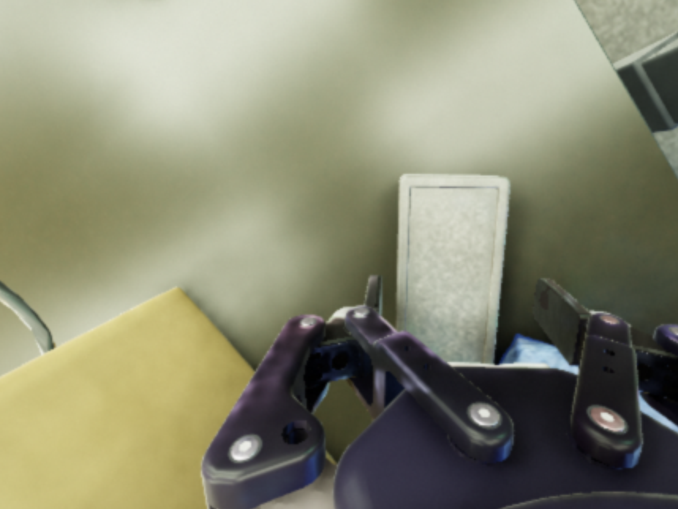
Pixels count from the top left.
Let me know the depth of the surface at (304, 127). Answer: About 177 mm from the camera.
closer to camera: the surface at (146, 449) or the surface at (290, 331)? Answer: Closer: the surface at (290, 331)
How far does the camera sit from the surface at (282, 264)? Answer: Somewhere near 204 mm.
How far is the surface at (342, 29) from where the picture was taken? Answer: 157 mm, roughly.
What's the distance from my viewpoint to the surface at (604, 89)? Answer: 137 mm or so.
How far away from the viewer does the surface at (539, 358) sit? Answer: Looks like 166 mm.
